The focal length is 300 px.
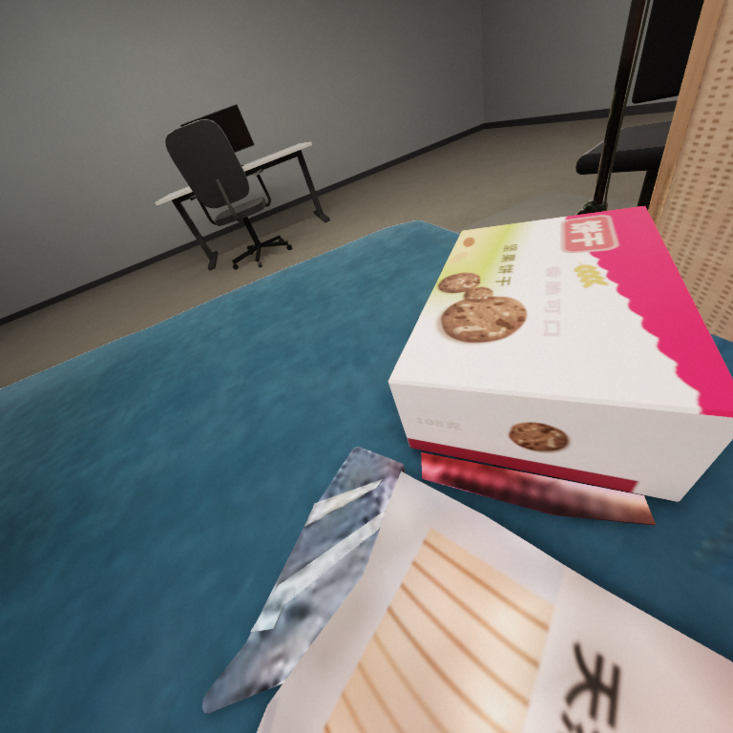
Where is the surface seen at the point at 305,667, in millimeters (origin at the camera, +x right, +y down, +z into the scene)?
(-20, 98, 98)

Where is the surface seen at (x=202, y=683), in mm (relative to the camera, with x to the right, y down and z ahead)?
(-58, 113, 108)

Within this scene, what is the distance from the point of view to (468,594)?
3.64 inches

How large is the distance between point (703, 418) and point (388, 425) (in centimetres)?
11.9

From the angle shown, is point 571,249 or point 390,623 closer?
point 390,623

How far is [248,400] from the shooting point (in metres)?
0.221

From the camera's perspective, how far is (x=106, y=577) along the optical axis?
0.149 m

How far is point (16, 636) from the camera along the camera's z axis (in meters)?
0.140

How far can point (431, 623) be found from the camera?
0.090m

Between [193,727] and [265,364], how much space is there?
0.196 m

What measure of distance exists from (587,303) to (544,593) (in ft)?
0.344

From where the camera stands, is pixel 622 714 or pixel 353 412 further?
pixel 353 412

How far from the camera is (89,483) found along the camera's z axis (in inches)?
8.01

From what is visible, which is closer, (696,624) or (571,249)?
(696,624)

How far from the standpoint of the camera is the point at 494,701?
0.073m

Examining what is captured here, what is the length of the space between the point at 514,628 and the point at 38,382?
20.52 inches

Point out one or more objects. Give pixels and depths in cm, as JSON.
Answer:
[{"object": "black stand", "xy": [618, 117], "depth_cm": 50.2}]

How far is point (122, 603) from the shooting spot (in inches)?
5.39
